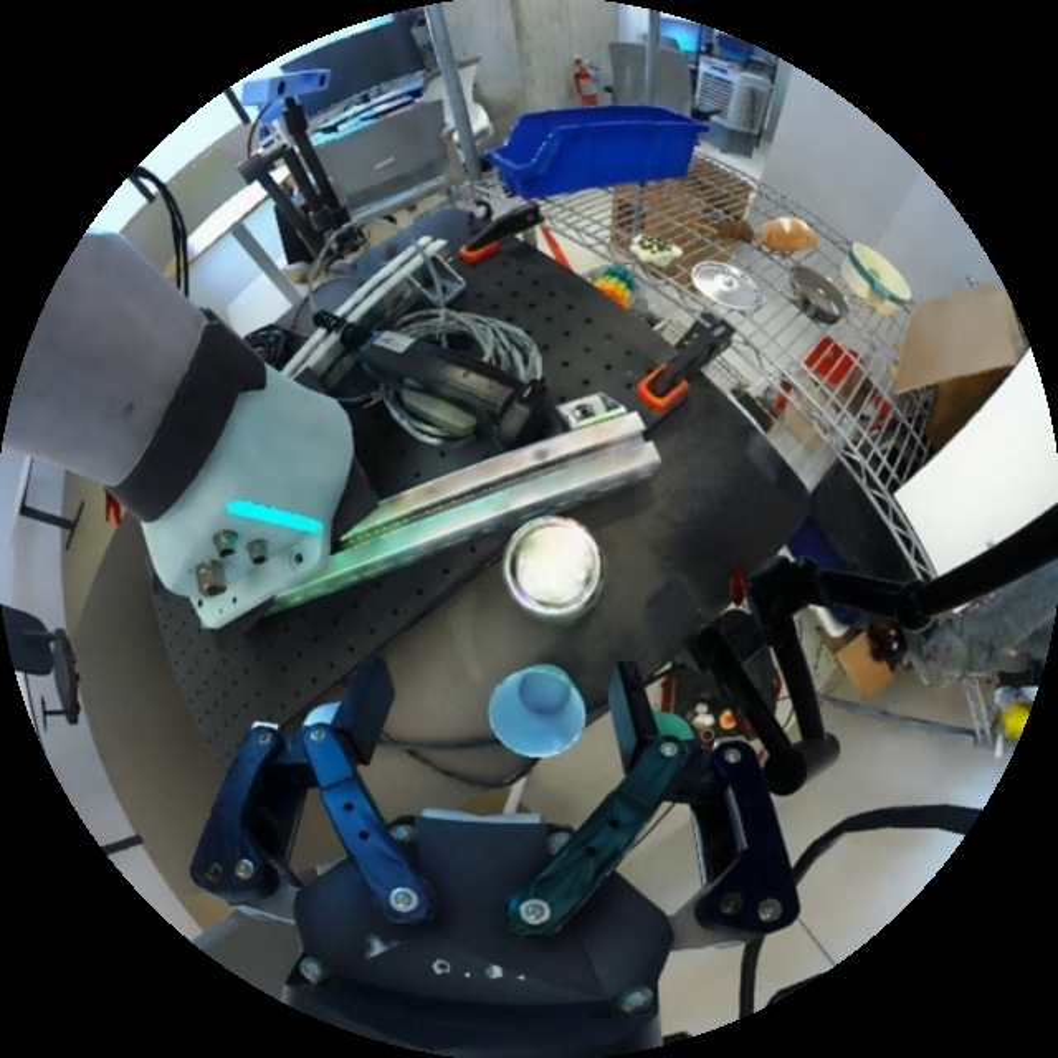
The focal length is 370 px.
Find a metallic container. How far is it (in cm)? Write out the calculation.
Position in the image: (556, 587)
Opposite edges: (502, 571), (607, 571)
Apparent size = 607 - 502 = 105 px
Real size ≈ 5.7 cm
Depth = focal length * real size / apparent size = 370 * 5.7 / 105 = 20.1 cm
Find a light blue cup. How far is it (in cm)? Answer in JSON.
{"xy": [524, 716], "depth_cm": 22.7}
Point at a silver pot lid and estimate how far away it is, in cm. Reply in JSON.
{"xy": [711, 273], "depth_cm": 35.3}
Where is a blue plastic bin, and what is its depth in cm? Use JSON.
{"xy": [627, 134], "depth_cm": 31.1}
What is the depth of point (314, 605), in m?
0.266
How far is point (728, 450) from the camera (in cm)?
27.0
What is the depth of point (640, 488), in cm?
27.1
